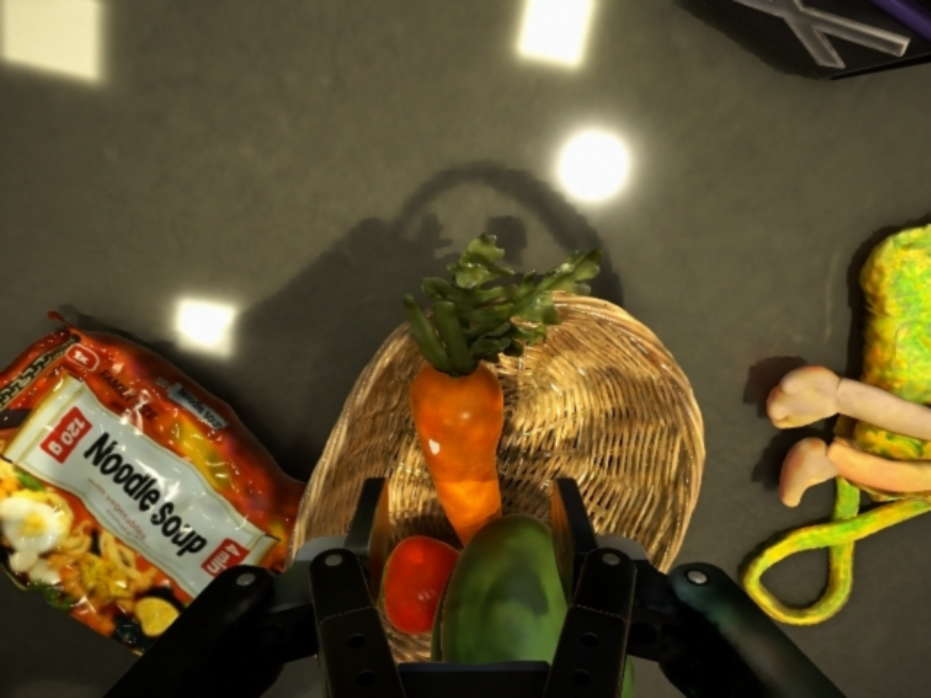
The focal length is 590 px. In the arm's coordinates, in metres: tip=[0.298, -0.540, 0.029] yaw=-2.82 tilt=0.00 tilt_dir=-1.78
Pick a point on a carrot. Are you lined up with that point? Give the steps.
Carrot: pixel (464, 420)
Where the gripper would land: (468, 432)
Error right in the picture ≈ -0.002 m
Error up in the picture ≈ 0.005 m
Picture right, in the arm's axes = (cos(yaw), sin(yaw)) = (cos(-2.82), sin(-2.82)) = (-0.949, -0.316)
Picture up, in the arm's axes = (-sin(yaw), cos(yaw)) = (0.316, -0.949)
Move = error right × picture right + error up × picture up = -0.002 × (-0.949, -0.316) + 0.005 × (0.316, -0.949) = (0.003, -0.004) m
Goal = tip + move = (0.298, -0.540) + (0.003, -0.004) = (0.301, -0.544) m
Distance to move = √(0.003² + (-0.004)²) = 0.005 m
Lined up (within 0.02 m)? 0.005 < 0.02, so yes
